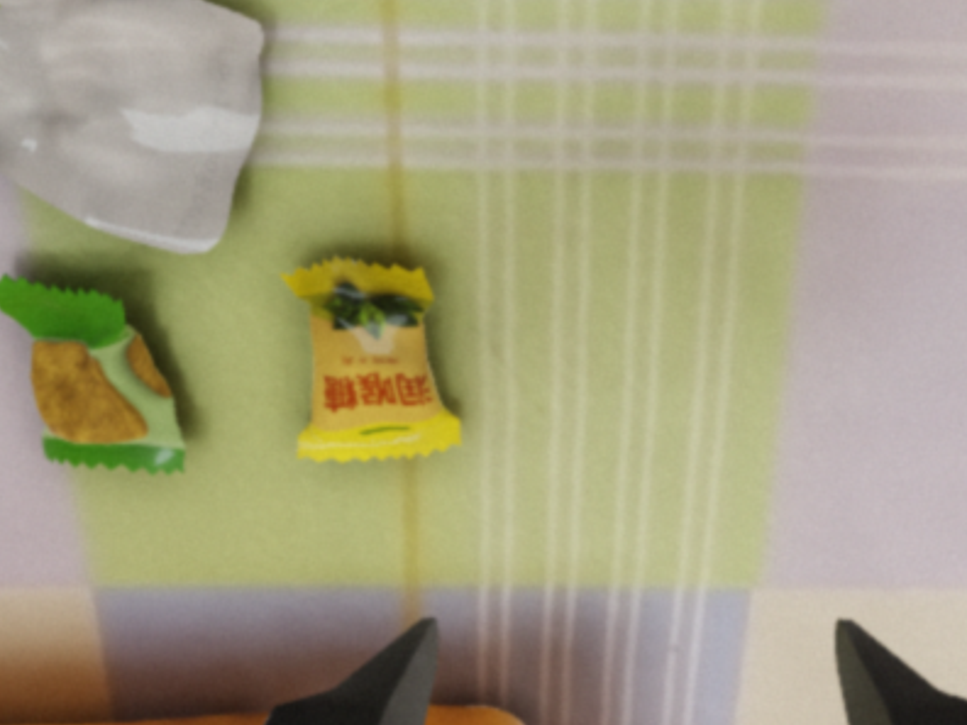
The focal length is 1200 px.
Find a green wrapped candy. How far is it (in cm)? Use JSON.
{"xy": [108, 396], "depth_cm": 21.7}
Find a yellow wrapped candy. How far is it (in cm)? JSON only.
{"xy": [399, 401], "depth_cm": 22.6}
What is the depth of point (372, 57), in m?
0.208
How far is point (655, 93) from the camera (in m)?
0.211
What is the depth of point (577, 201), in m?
0.220
